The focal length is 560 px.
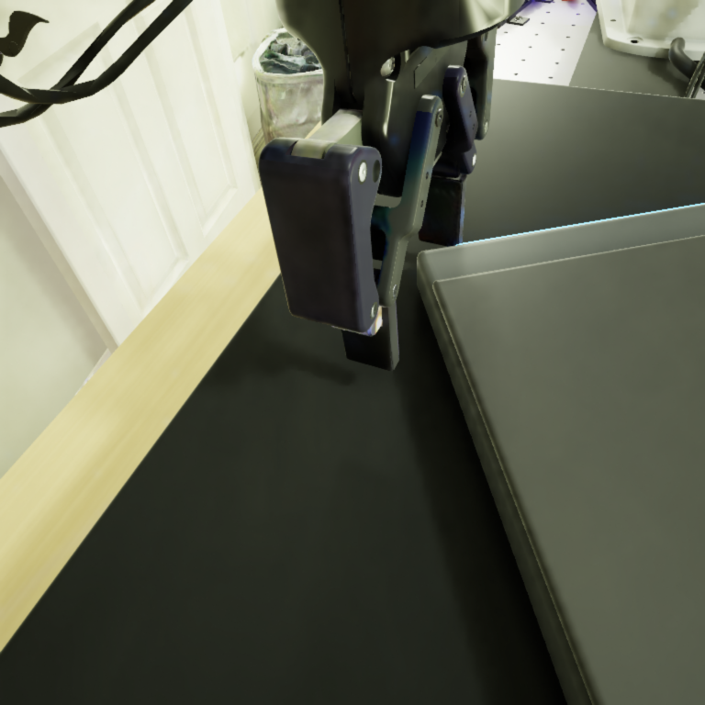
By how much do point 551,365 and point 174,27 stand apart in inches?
56.72

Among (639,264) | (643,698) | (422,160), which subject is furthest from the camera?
(639,264)

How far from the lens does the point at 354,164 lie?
139mm

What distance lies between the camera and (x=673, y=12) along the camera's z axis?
557mm

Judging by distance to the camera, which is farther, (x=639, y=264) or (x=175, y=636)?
(x=639, y=264)

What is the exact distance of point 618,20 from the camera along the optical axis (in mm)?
616

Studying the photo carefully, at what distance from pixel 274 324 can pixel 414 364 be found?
74 millimetres

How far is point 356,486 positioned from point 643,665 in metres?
0.108

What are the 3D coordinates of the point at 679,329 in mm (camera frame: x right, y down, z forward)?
(127, -9, 217)

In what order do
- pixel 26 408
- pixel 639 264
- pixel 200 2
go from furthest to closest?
1. pixel 200 2
2. pixel 26 408
3. pixel 639 264

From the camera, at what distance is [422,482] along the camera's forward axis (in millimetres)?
216

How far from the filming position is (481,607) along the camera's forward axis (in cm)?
18.5

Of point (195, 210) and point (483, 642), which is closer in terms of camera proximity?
point (483, 642)

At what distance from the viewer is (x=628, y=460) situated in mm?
183

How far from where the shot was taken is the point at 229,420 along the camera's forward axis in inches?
9.54

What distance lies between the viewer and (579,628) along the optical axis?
0.151 meters

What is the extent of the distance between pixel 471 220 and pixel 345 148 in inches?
7.63

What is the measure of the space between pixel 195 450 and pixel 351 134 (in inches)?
5.68

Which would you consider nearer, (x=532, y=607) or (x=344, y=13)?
(x=344, y=13)

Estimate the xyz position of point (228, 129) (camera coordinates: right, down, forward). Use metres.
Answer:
(-0.365, -0.653, 1.638)

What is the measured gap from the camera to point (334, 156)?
14.0cm

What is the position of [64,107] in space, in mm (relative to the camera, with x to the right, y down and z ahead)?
(-536, -456, 1041)

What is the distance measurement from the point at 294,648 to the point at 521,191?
27.5cm
